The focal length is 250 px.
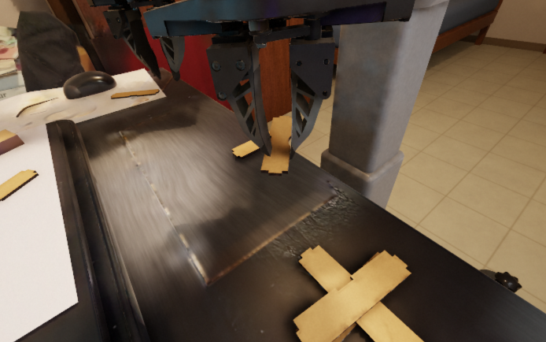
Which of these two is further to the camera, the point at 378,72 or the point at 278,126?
the point at 378,72

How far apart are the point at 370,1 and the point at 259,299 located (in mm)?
188

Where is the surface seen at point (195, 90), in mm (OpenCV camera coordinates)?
(-149, -152, 464)

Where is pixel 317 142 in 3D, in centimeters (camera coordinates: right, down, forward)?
(28.1, -18.4, 161.4)

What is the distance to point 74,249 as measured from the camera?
17.1cm

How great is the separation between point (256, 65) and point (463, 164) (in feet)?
5.23

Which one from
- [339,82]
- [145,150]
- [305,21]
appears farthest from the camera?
[339,82]

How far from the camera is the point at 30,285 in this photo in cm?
14.9

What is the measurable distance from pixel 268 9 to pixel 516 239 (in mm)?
1376

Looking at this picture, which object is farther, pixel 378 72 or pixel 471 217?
pixel 471 217

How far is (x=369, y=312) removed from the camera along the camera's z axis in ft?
0.51

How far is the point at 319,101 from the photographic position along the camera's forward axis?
0.547ft

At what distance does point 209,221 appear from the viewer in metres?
0.23

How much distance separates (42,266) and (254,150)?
210 millimetres

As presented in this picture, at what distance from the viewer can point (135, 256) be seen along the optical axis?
203 mm

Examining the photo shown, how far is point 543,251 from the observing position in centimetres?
97.4

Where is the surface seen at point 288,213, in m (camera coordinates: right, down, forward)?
(0.013, 0.040, 0.228)

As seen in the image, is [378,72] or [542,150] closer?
[378,72]

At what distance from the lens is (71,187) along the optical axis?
0.23 meters

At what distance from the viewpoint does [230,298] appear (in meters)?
0.17

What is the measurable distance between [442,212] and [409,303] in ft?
3.90

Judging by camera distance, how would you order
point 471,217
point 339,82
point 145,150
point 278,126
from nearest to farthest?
point 278,126
point 145,150
point 339,82
point 471,217

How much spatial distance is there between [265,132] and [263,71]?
5.020 ft
